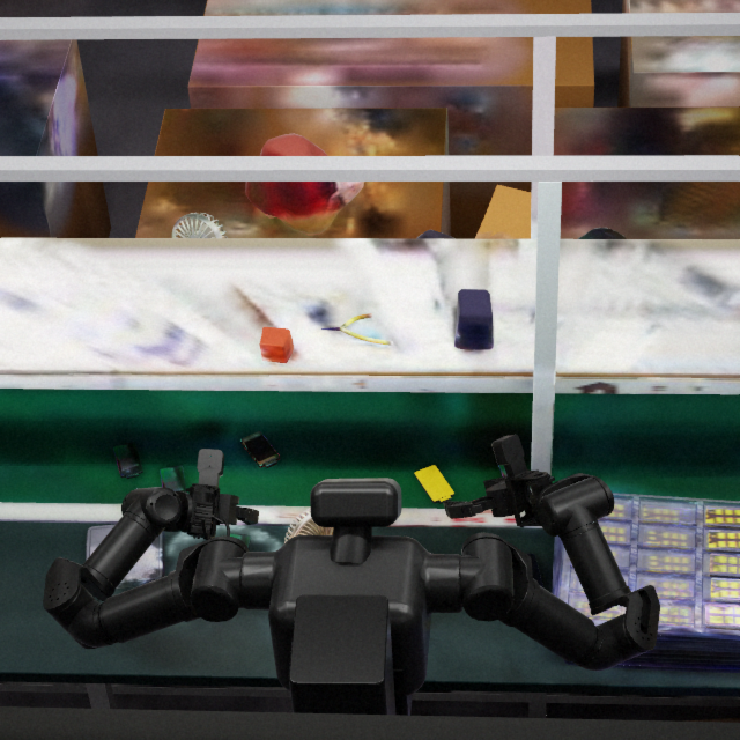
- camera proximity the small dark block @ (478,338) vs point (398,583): Point (398,583)
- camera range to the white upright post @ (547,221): 3.39 metres
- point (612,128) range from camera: 4.99 metres
